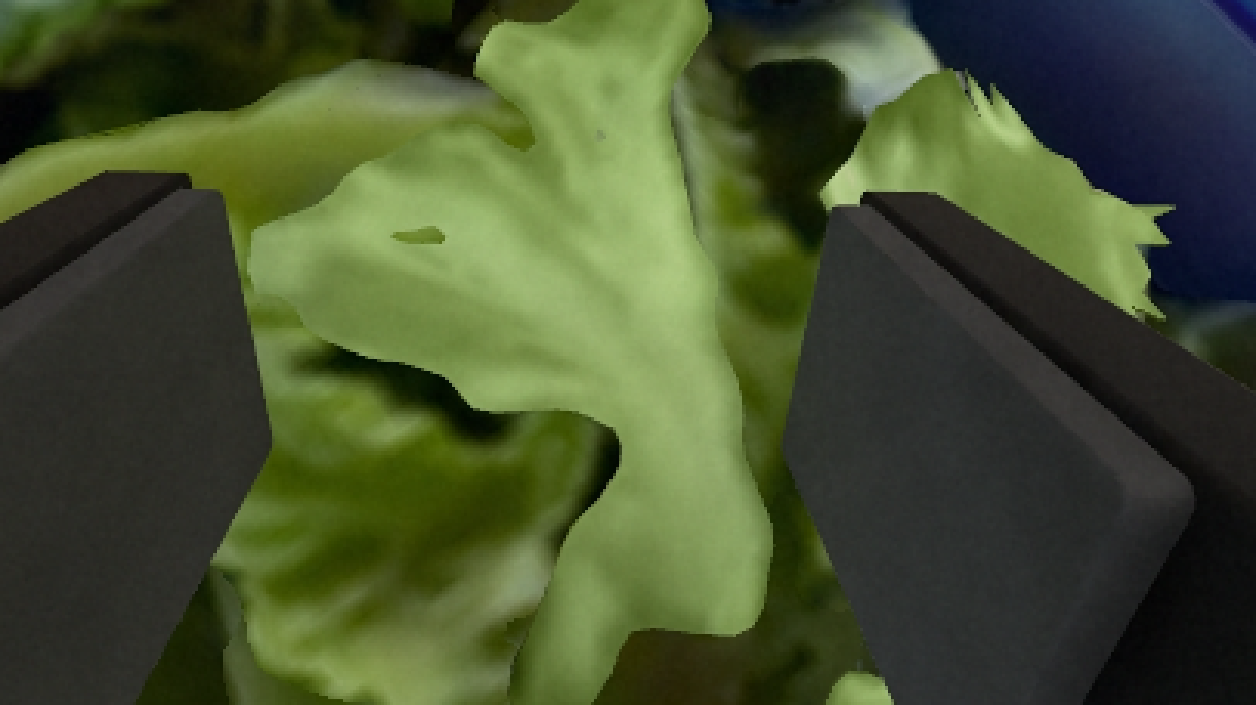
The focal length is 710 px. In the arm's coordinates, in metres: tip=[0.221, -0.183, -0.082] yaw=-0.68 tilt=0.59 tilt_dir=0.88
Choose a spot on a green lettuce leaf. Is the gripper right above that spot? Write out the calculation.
Green lettuce leaf: pixel (530, 236)
Spot straight below the gripper: (534, 339)
Gap right in the picture ≈ -0.001 m
Gap up in the picture ≈ 0.012 m
Picture right, in the arm's axes = (cos(yaw), sin(yaw)) = (cos(-0.68), sin(-0.68)) = (0.778, -0.629)
Picture up, in the arm's axes = (-sin(yaw), cos(yaw)) = (0.629, 0.778)
Move = gap right * picture right + gap up * picture up = -0.001 * (0.778, -0.629) + 0.012 * (0.629, 0.778) = (0.007, 0.010) m
New position = tip + move = (0.221, -0.183) + (0.007, 0.010) = (0.228, -0.173) m
Length of the move = sqrt(0.007^2 + 0.010^2) = 0.012 m
Lined up (within 0.02 m)? 0.012 < 0.02, so yes
